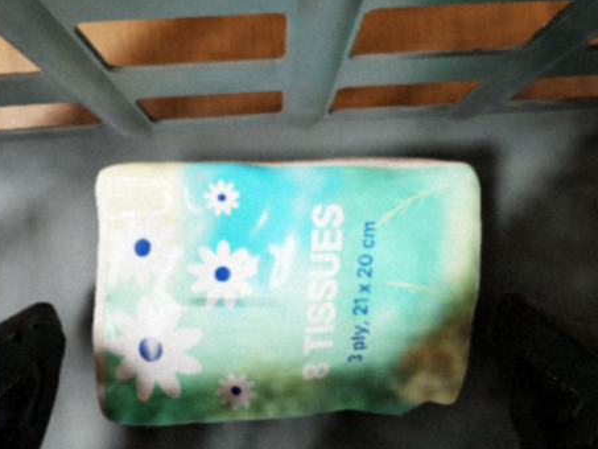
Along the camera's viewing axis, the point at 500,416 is eleven centimetres out.
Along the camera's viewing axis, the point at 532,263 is eleven centimetres out.
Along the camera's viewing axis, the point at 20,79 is six centimetres out.
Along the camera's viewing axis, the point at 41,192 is ten centimetres out.
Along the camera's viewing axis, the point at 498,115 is ten centimetres out.
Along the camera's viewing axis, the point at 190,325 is eight centimetres out.
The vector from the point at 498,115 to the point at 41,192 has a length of eleven centimetres.
